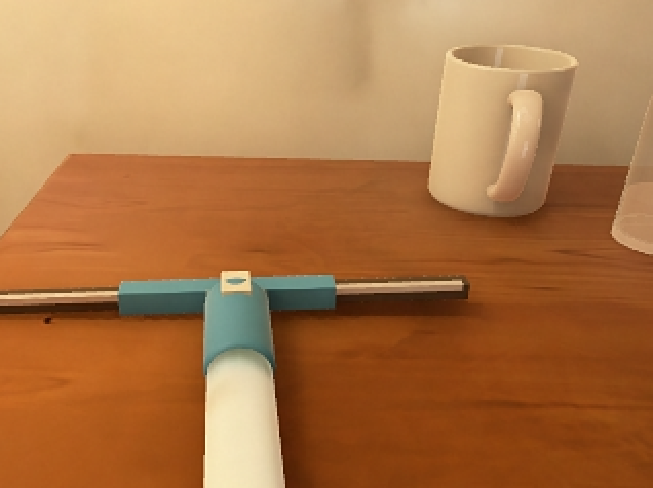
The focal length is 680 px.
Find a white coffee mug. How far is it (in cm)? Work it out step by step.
Pixel: (481, 158)
Edges: (437, 119), (560, 140)
Apparent span = √((560 − 437)² + (140 − 119)²) = 125 px
Real span ≈ 7.8 cm
Depth = focal length × real span ÷ apparent span = 680 × 7.8 ÷ 125 = 42.4 cm
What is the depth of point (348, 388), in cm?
30.1
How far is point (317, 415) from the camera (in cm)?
28.6
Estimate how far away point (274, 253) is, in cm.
41.4
